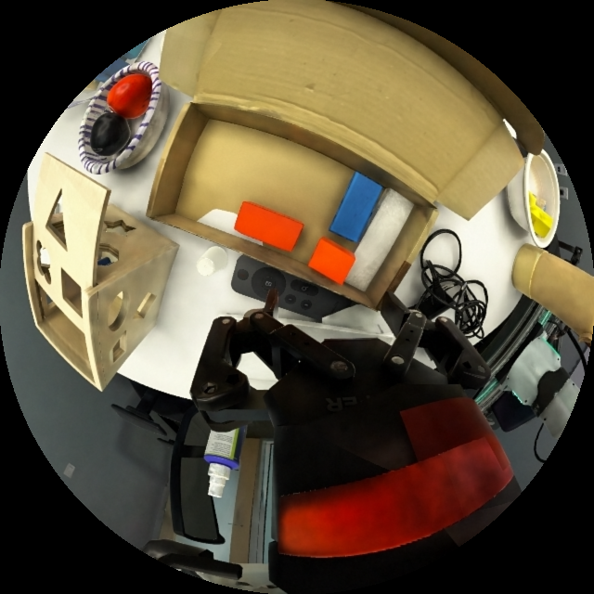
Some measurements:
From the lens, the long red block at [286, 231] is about 0.179 m away.
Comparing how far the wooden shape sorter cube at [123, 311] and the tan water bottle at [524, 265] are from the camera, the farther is the tan water bottle.
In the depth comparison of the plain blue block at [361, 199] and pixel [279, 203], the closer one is the plain blue block at [361, 199].
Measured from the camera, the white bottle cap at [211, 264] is 0.190 m away.
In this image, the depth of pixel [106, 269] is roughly 0.112 m.
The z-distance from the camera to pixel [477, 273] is 0.228 m.
